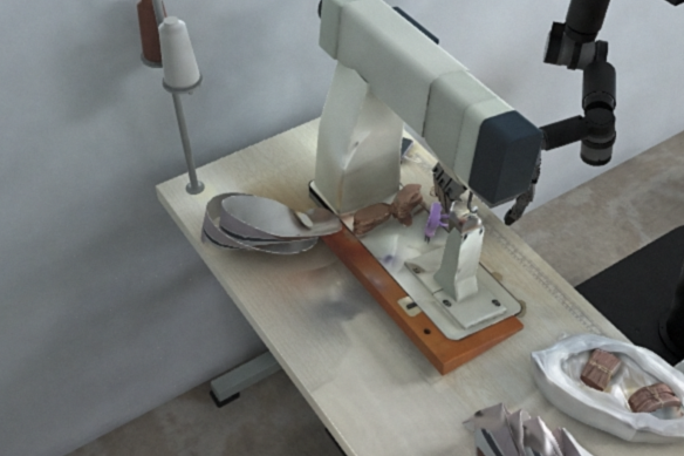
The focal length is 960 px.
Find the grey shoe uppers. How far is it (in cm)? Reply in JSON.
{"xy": [282, 222], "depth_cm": 194.8}
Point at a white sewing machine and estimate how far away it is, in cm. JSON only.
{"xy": [472, 124], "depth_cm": 158.9}
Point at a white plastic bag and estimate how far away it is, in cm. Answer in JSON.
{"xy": [549, 363], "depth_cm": 167.0}
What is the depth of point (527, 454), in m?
1.491
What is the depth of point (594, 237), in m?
3.081
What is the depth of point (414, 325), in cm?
176.8
